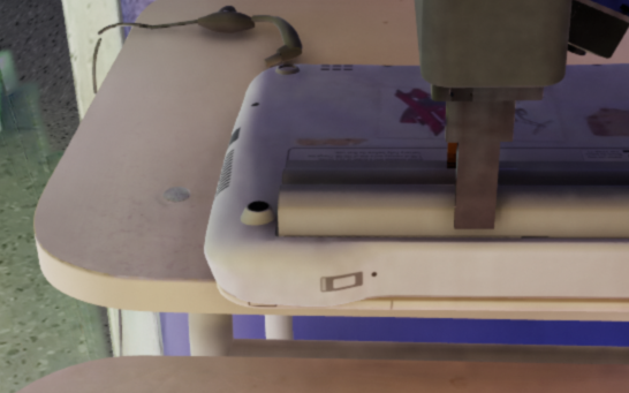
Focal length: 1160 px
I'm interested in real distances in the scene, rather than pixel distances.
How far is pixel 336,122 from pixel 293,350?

115 millimetres

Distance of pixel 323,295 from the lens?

456 millimetres

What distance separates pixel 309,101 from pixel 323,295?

146 millimetres

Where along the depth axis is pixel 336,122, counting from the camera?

549 millimetres

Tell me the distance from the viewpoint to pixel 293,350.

571 millimetres

